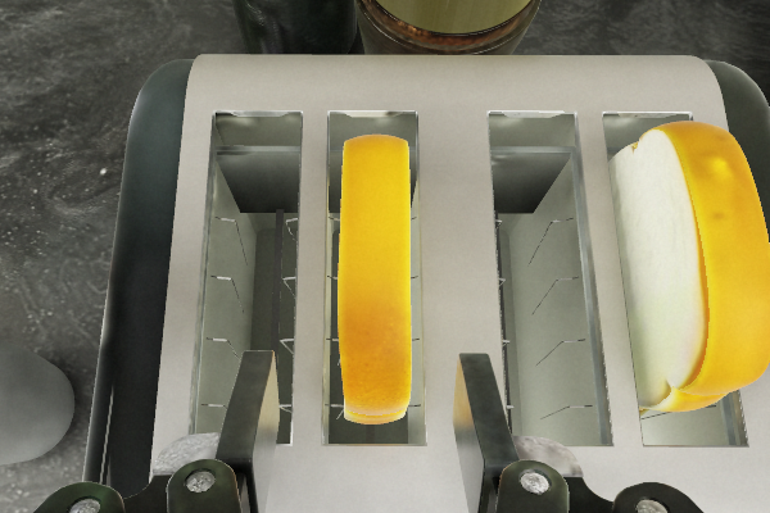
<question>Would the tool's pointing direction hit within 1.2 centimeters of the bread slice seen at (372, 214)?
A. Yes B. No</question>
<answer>B</answer>
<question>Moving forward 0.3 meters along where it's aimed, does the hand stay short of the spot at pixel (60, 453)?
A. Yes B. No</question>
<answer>B</answer>
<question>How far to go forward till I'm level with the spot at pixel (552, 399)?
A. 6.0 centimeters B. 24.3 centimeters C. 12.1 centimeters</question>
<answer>C</answer>
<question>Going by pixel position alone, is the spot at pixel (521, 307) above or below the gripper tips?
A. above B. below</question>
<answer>A</answer>
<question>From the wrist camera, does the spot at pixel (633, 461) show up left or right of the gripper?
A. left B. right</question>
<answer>B</answer>
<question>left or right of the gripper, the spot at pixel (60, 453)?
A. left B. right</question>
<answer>A</answer>
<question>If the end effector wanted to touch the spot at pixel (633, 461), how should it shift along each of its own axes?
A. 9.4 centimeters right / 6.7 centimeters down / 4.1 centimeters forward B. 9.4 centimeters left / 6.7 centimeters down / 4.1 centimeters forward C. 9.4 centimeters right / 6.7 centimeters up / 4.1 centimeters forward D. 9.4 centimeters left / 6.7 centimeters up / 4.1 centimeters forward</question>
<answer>A</answer>
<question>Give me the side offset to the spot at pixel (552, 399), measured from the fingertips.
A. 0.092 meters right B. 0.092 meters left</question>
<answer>A</answer>
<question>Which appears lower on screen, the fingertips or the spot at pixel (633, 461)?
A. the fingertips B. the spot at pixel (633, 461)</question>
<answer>B</answer>
